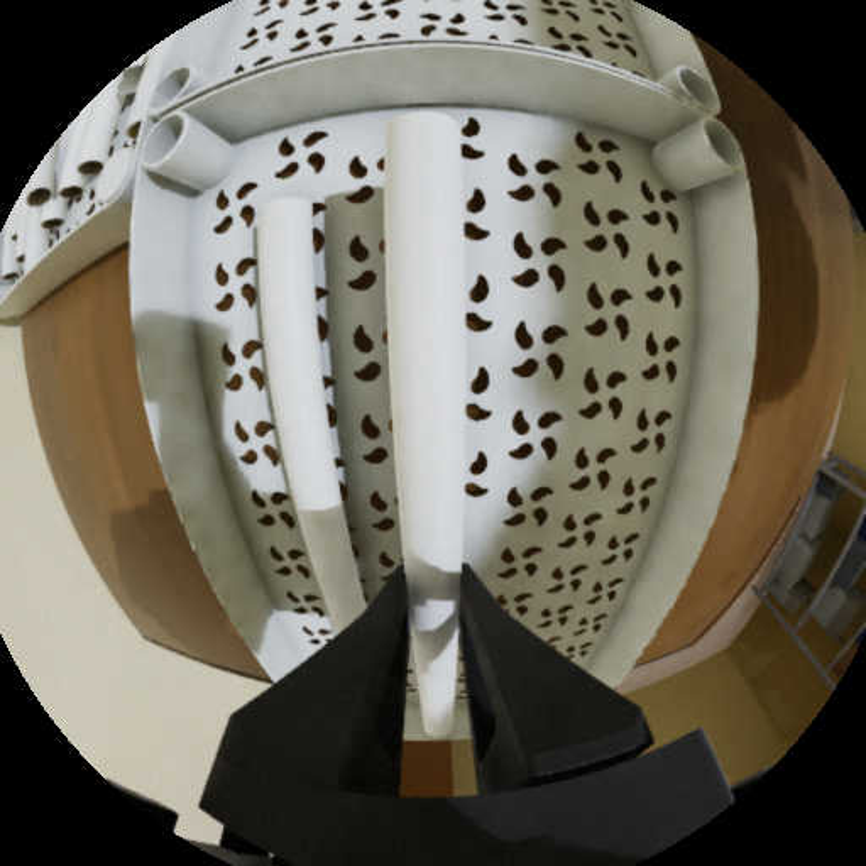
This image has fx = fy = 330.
Looking down the gripper's axis, the fingertips are behind the white tray at (266, 104) by 10mm.
To reach the white tray at (266, 104), the hand has to go left.
